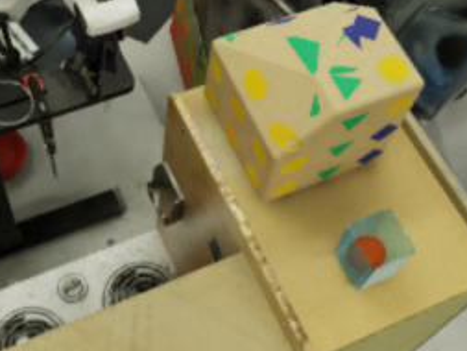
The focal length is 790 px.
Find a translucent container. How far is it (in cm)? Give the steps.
Position in the image: (362, 278)
Edges: (341, 266), (404, 230)
Size in the image = √((404 - 341)² + (266 - 230)²) = 73 px
Physical size ≈ 8.7 cm
Depth = focal length · physical size / size in the image = 790 · 8.7 / 73 = 94.2 cm
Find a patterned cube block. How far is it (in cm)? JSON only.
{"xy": [333, 108], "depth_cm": 85.4}
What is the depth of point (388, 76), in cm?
87.5
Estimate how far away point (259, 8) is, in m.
1.218
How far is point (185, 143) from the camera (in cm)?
105.6
